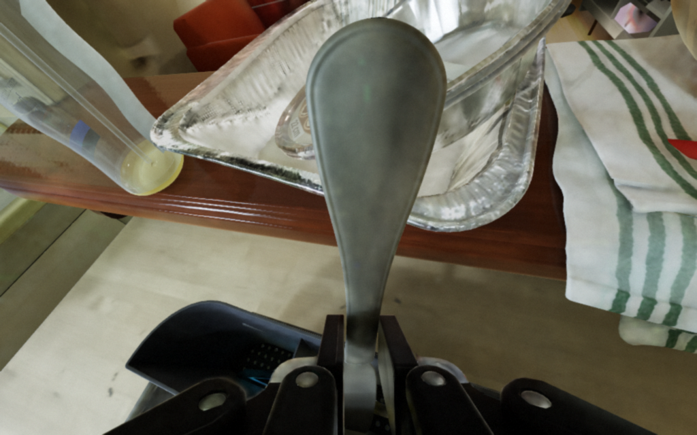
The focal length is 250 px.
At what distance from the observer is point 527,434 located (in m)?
0.045

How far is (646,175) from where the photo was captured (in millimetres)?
154

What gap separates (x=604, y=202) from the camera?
0.506ft

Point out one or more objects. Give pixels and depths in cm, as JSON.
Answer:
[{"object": "red utensil", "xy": [683, 145], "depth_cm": 16.3}]

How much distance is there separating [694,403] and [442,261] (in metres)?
0.256

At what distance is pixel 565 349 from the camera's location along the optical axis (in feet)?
0.815

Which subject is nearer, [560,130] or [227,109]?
[560,130]

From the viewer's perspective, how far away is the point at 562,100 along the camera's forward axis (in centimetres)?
21.3

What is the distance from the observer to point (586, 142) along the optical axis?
0.617ft

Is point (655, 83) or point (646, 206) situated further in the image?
point (655, 83)

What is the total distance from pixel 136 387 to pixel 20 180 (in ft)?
1.002

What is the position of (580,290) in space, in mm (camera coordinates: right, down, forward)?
(138, 43, 147)

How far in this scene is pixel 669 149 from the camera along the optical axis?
0.162 meters

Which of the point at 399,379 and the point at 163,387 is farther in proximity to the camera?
the point at 163,387

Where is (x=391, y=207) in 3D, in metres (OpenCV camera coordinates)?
(0.011, -0.002, 0.061)

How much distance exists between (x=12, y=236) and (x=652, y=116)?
3.639 feet

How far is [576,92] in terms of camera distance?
0.660 ft

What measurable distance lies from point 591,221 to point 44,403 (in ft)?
1.955
